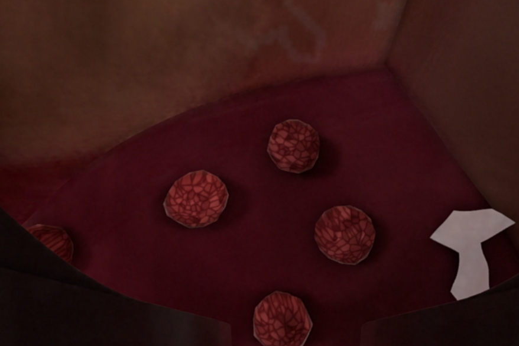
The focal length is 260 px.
How much should the hand move up or down, in its own frame, to line up with the white scrap near [482, 226]? No need to be exact.
The white scrap near [482, 226] is 3cm up.
how far should the hand go to the side and up or down to be in front of the spot at [239, 254]
No need to be exact.
3cm to the left and 1cm up should do it.
Compute the x-y correction (end-effector frame, no approach) needed to point the gripper at the spot at [111, 249]. No need to be exact.
Adjust 10cm to the left and 2cm up.
After a 5.8cm push forward along its pointing axis, is the end effector still shy of the white scrap near [482, 226]?
no
Which side would I find the white scrap near [482, 226] on relative to my fingers, left or right?
I'd say right.
